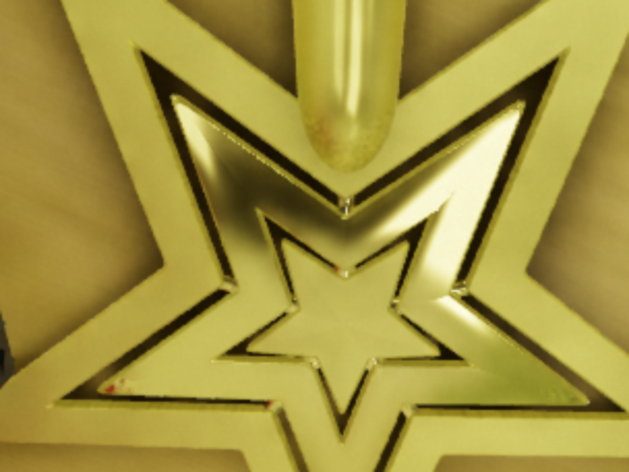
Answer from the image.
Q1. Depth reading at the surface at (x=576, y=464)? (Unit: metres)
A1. It's roughly 0.116 metres from the lens.

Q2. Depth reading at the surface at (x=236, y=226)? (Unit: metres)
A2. It's roughly 0.103 metres from the lens.

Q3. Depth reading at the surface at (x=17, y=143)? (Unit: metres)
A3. It's roughly 0.112 metres from the lens.

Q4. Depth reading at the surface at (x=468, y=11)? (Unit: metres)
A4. It's roughly 0.102 metres from the lens.

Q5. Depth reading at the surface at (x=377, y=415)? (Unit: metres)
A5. It's roughly 0.111 metres from the lens.

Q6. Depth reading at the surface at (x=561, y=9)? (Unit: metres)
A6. It's roughly 0.092 metres from the lens.

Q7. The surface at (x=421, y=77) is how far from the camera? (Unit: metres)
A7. 0.105 metres.

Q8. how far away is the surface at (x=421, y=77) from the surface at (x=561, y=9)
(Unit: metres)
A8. Close to 0.024 metres.

